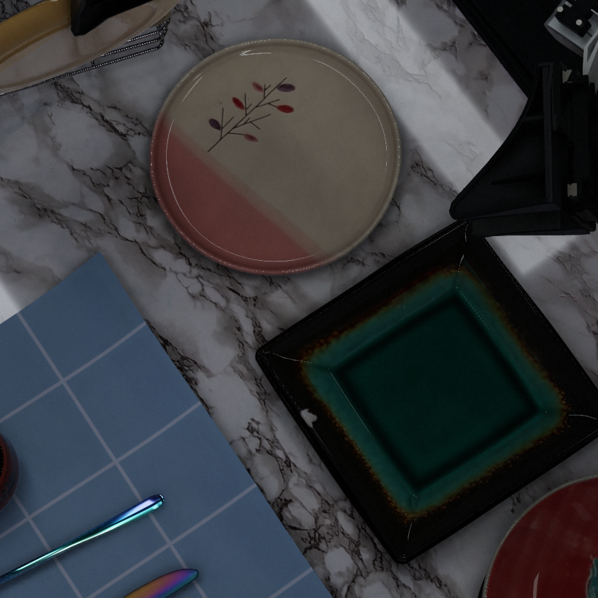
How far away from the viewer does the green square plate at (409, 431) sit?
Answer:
1.78 m
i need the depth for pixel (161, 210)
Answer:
1.86 m
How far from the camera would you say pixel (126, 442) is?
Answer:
1.80 m
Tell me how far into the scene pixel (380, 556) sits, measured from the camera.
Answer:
1.77 m
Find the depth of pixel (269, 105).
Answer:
1.88 m
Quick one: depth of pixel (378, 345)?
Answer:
1.80 m
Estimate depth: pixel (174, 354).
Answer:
1.82 m
